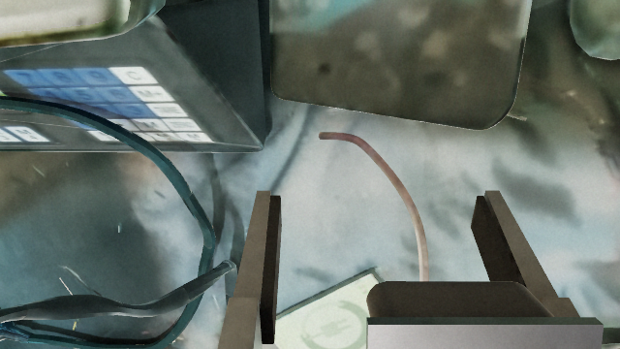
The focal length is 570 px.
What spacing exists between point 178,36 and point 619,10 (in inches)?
5.64

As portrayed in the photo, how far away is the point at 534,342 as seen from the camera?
2.58 inches

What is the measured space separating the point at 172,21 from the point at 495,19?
3.84 inches

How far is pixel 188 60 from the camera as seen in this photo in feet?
0.582

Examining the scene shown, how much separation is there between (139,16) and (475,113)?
0.108m

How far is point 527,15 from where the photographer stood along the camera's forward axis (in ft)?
0.564

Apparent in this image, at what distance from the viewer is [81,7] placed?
0.135 meters

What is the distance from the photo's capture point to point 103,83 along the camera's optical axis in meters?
0.198

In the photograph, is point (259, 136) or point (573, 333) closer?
point (573, 333)

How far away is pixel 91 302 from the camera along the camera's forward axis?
181 mm

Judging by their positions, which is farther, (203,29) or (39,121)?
(39,121)

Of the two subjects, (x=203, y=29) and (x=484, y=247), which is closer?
(x=484, y=247)

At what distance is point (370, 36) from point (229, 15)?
0.173 feet

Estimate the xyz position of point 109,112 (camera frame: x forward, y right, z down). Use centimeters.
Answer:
(22.0, -7.8, -2.4)

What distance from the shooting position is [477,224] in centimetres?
16.7

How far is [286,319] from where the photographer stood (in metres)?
0.285

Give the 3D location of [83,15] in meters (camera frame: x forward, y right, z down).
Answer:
(0.136, -0.054, -0.038)

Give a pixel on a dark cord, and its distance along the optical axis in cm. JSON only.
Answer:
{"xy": [74, 112], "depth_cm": 21.0}
